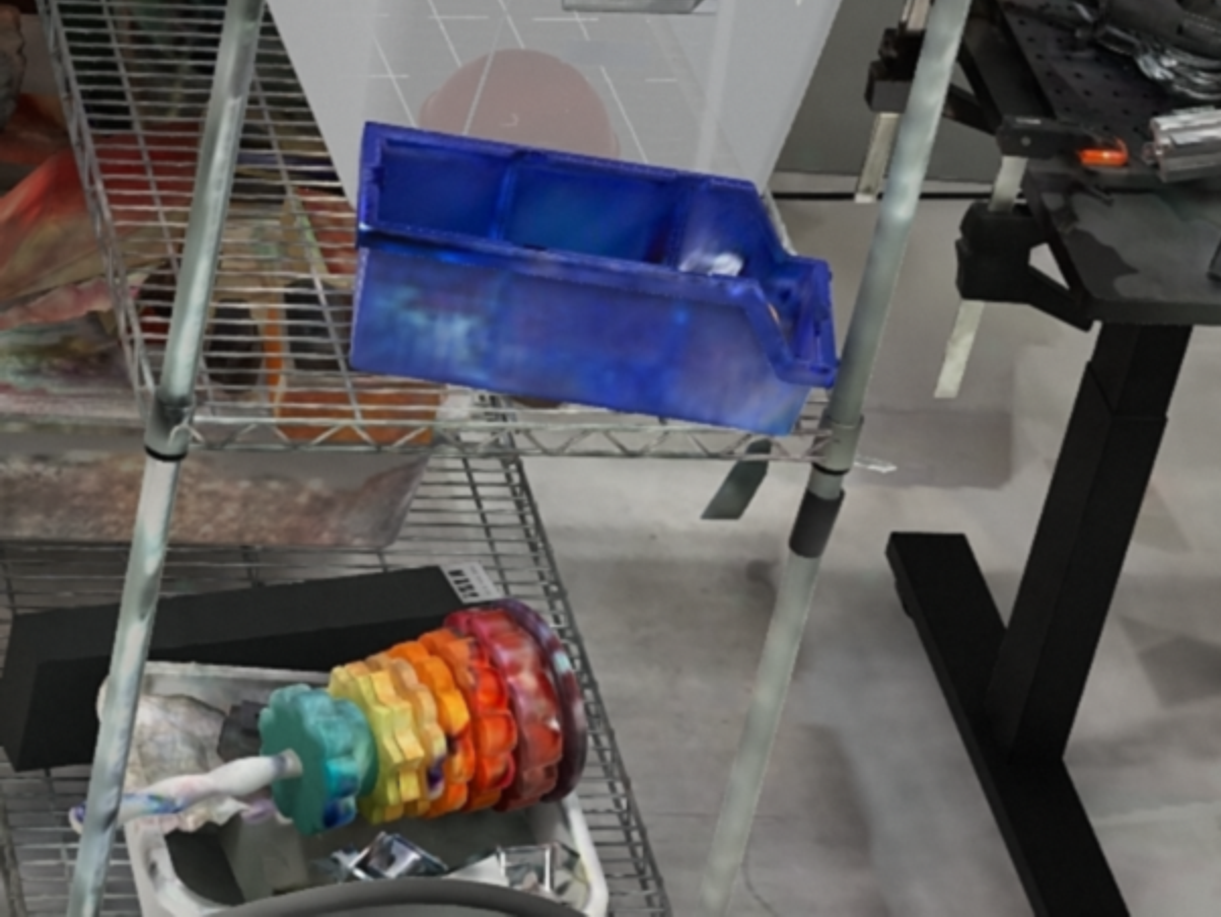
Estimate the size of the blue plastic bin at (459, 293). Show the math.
Physical span ≈ 36.4 cm
Opposite edges: (355, 244), (833, 319)
Span in the image = √((833 - 355)² + (319 - 244)²) = 484 px
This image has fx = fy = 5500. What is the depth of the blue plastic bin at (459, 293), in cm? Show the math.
Distance from the camera = focal length × physical span / span in the image = 5500 × 36.4 / 484 = 413.6 cm
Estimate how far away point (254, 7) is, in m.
3.684
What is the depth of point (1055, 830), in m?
4.723
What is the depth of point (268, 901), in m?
3.213
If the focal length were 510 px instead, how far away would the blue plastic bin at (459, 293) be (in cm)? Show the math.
Distance from the camera = focal length × physical span / span in the image = 510 × 36.4 / 484 = 38.4 cm
